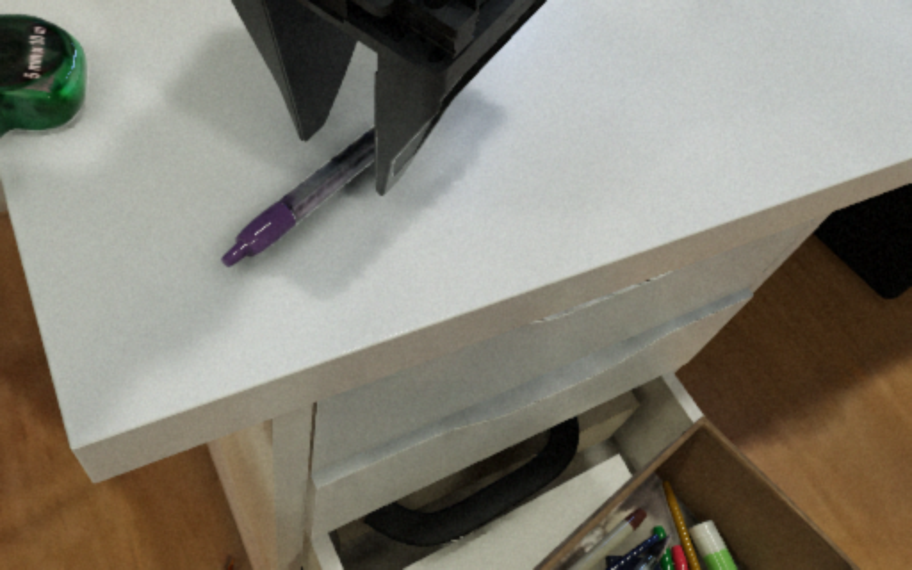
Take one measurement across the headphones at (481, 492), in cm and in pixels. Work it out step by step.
Physical size ≈ 16.6 cm
Edge pixels: (387, 537), (576, 448)
Apparent size = √((576 − 387)² + (537 − 448)²) = 209 px
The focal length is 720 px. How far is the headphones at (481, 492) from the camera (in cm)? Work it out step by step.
Depth = focal length × physical size ÷ apparent size = 720 × 16.6 ÷ 209 = 57.2 cm
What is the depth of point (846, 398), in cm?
119.8
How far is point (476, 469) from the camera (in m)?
0.561
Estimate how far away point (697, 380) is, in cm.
115.7
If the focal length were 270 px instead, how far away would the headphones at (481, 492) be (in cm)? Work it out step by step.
Depth = focal length × physical size ÷ apparent size = 270 × 16.6 ÷ 209 = 21.4 cm
